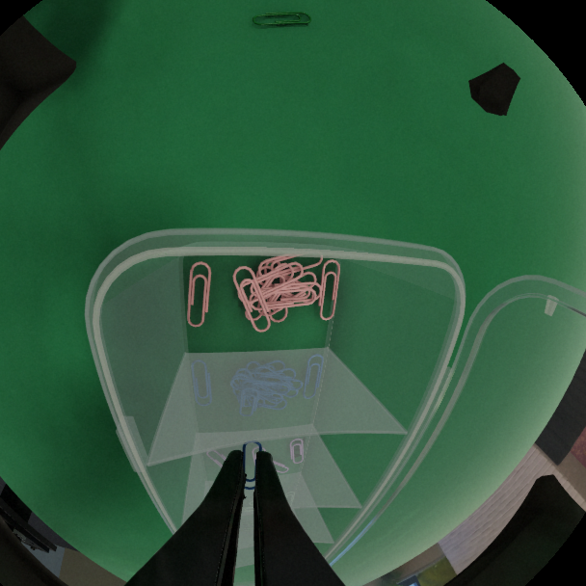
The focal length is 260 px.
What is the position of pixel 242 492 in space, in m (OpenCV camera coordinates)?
(-0.016, 0.069, 0.072)

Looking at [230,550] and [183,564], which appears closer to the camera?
[183,564]

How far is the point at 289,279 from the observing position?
0.348 feet

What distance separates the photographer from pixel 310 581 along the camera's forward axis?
2.8 centimetres

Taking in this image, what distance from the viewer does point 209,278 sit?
0.326ft

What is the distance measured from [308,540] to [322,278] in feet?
0.313

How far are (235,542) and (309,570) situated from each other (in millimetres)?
43

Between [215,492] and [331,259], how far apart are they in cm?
9.7

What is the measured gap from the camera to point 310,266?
0.108 m

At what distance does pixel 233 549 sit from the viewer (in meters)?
0.055

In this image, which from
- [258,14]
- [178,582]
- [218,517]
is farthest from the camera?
[258,14]

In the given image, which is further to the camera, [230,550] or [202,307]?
[202,307]

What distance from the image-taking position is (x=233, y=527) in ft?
0.200

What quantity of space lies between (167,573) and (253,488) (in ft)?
0.222

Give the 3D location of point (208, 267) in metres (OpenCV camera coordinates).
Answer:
(-0.033, -0.010, 0.098)

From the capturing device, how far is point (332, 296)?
117 millimetres

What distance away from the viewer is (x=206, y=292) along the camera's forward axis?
0.332 feet
